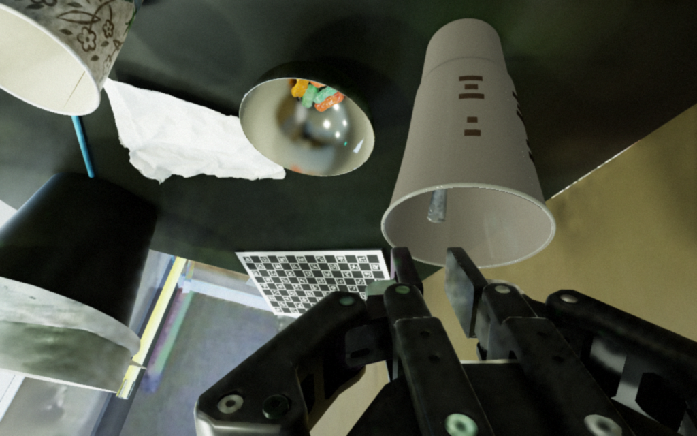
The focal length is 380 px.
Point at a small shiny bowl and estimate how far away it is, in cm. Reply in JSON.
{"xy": [282, 121], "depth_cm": 39.0}
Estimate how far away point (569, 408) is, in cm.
7.3
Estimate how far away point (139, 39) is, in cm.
35.9
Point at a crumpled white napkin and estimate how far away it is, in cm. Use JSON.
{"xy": [199, 148], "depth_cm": 46.9}
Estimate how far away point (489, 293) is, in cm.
12.2
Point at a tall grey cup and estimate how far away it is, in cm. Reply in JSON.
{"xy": [467, 133], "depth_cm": 21.4}
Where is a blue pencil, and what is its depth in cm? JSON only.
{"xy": [75, 118], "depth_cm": 46.5}
